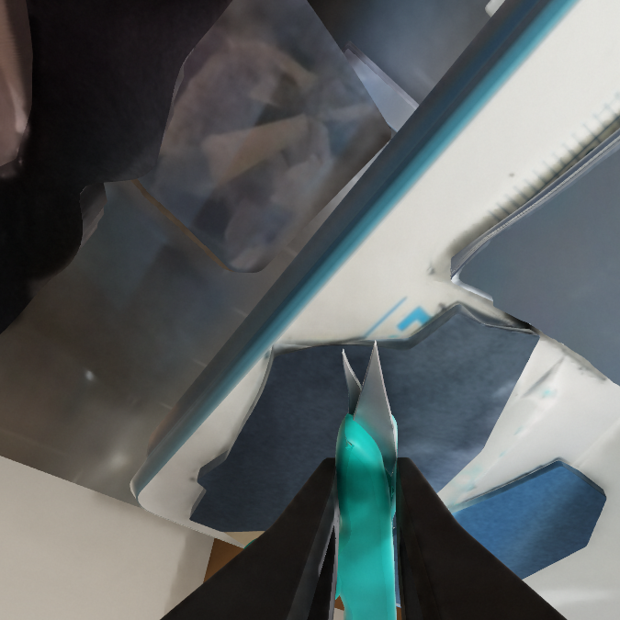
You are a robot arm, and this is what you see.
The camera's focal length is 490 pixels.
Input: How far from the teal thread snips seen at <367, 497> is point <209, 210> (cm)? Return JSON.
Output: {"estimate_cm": 59.6}
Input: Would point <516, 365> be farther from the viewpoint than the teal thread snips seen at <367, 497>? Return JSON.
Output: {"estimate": true}
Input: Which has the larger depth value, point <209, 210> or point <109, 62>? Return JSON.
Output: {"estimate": "point <209, 210>"}
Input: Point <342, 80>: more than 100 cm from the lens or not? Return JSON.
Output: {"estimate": false}
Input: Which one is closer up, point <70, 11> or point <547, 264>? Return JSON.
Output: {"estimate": "point <547, 264>"}
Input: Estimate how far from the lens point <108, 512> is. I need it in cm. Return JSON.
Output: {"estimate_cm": 163.2}
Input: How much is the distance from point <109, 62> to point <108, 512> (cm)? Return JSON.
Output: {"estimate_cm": 158.4}
